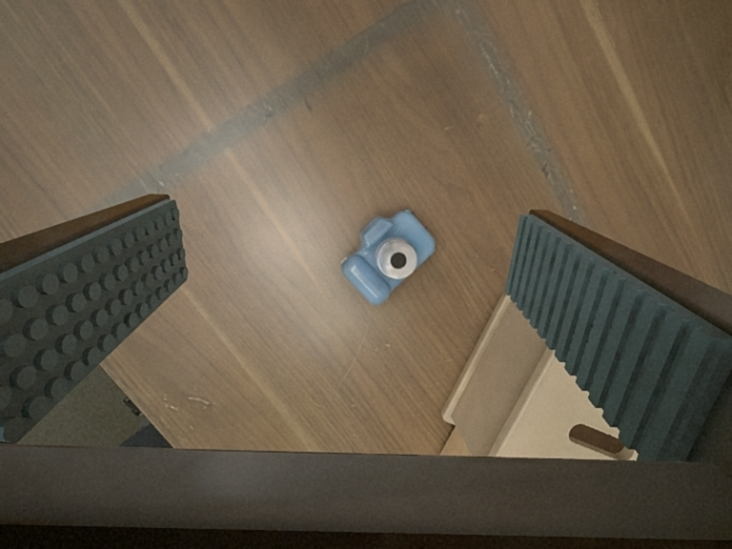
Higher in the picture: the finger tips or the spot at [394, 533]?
The finger tips.
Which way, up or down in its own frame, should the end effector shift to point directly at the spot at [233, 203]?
Down.
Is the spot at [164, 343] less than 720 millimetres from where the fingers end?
Yes.
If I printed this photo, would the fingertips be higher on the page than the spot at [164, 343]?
Yes.
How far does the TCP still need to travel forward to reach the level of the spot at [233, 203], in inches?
9.4 inches.
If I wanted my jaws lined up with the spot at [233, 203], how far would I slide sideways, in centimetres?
Left: 11.5 centimetres.
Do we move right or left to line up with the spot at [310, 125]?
Left.
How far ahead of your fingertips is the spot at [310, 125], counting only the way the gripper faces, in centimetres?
25.8 centimetres.
